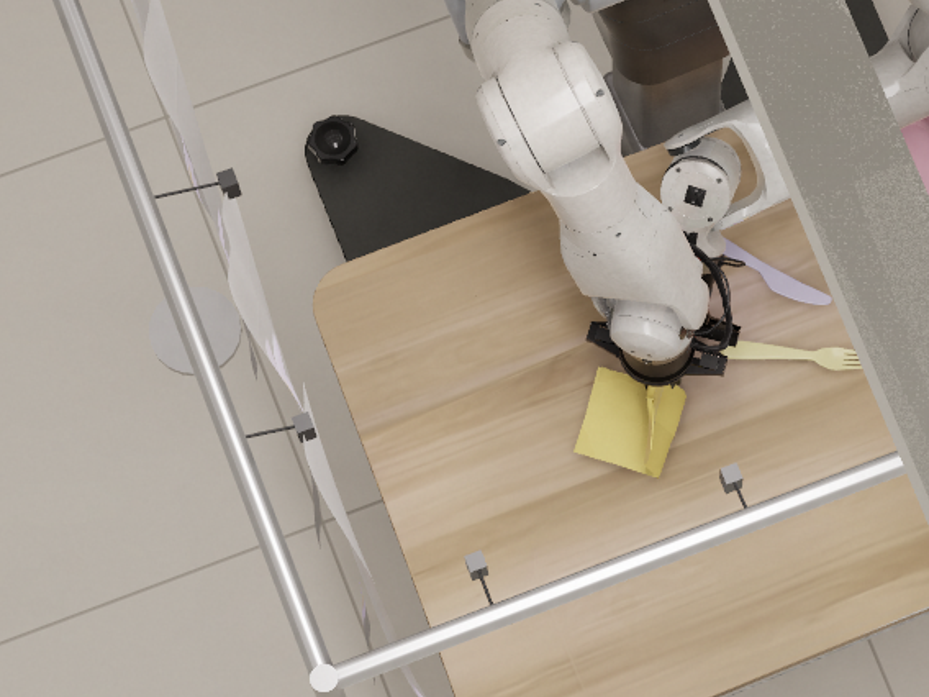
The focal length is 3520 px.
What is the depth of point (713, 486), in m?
3.822
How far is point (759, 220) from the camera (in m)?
3.901
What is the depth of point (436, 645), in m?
2.703
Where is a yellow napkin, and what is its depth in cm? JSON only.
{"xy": [625, 428], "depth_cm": 382.4}
